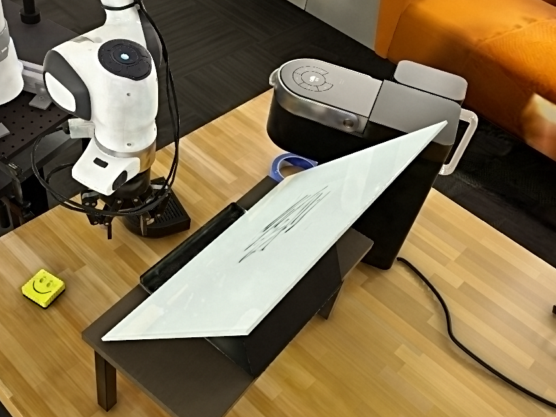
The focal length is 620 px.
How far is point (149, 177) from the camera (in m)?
0.94
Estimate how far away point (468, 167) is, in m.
2.52
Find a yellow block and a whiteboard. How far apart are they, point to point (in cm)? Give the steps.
Yellow block: pixel (42, 285), depth ≈ 101.8 cm
Whiteboard: pixel (270, 251), depth ≈ 67.8 cm
Gap in the image plane ≈ 35.8 cm
Depth gap = 101.8 − 67.8 = 34.0 cm
Total distance = √(gap in the image plane² + depth gap²) = √(35.8² + 34.0²) = 49.4 cm
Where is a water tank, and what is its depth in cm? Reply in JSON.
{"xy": [473, 121], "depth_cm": 104.4}
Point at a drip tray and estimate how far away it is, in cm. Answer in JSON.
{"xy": [134, 228], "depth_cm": 112.4}
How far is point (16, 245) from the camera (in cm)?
109.4
